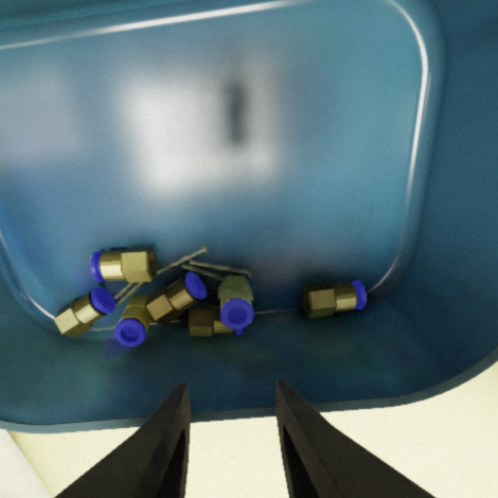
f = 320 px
Input: For pixel [390, 313], what's the left/right correction for the gripper? Reply in plain English.
Output: 8.3 cm to the right.
Input: right of the claw: pixel [191, 101]? (yes/no)
Output: No
Input: What lateral offset separates pixel [214, 361] from the gripper's fingertips? Reply in plain English.
Output: 0.8 cm to the left, more or less.
Input: What's the along-axis gap between the gripper tips and the pipe connector at [230, 290]? Reply in plain English.
Output: Close to 5.3 cm.
Input: Project the fingertip-to-pixel [191, 101] vector onto the approach axis: how long is it? Reply in plain English.
Output: Pixel [191, 101]: 7.2 cm.
Input: how about the pipe connector at [230, 290], up or down from the gripper's centerline in the gripper cam? Reply in plain English.
Output: It's up.
